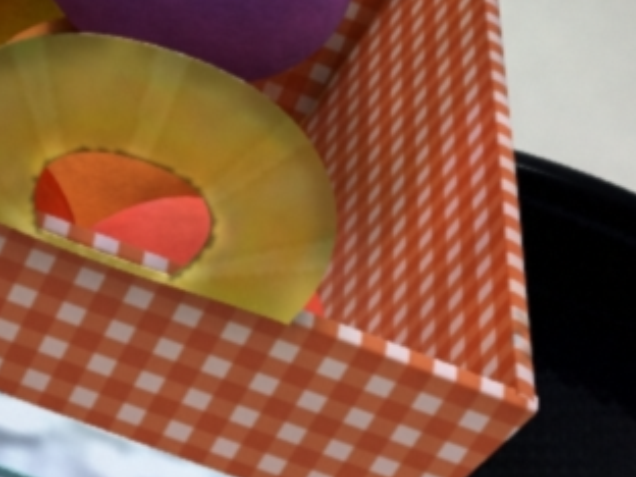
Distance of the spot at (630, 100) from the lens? approximately 97.4 cm
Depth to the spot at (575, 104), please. approximately 95.4 cm
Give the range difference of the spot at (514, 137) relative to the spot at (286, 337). approximately 34.0 cm
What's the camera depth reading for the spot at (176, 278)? approximately 56.6 cm
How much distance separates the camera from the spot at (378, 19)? approximately 81.0 cm
